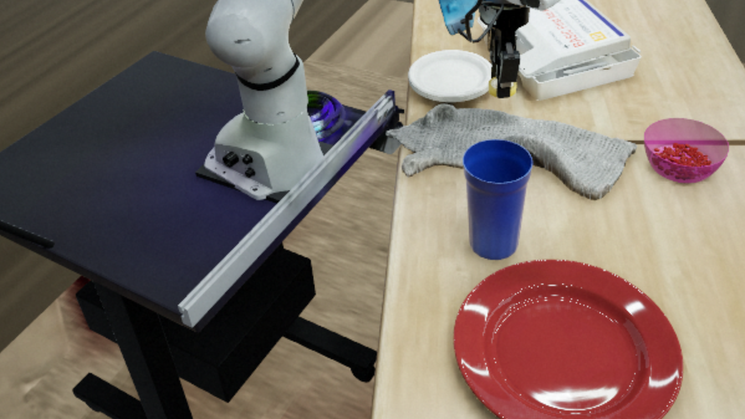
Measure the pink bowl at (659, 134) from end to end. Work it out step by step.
Physical size ≈ 12.3 cm
Endpoints: (645, 150), (728, 150)
Apparent size = 728 - 645 = 83 px
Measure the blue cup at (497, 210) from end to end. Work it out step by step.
Physical size ≈ 16.4 cm
Endpoints: (497, 139), (497, 259)
Apparent size = 259 - 139 = 120 px
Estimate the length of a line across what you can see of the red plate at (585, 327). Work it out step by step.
Physical size ≈ 25.7 cm
Endpoints: (457, 315), (680, 390)
Apparent size = √((680 - 457)² + (390 - 315)²) = 235 px
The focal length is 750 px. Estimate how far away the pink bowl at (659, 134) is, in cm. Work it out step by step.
Depth = focal length × physical size / apparent size = 750 × 12.3 / 83 = 111.1 cm
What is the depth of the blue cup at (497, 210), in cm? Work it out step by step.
Depth = focal length × physical size / apparent size = 750 × 16.4 / 120 = 102.5 cm
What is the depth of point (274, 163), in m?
1.28
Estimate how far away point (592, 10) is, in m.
1.39
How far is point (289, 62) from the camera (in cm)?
118.3
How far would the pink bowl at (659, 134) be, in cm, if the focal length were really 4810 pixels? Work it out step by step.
Depth = focal length × physical size / apparent size = 4810 × 12.3 / 83 = 712.8 cm
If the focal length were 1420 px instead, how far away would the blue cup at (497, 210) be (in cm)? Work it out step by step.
Depth = focal length × physical size / apparent size = 1420 × 16.4 / 120 = 194.1 cm
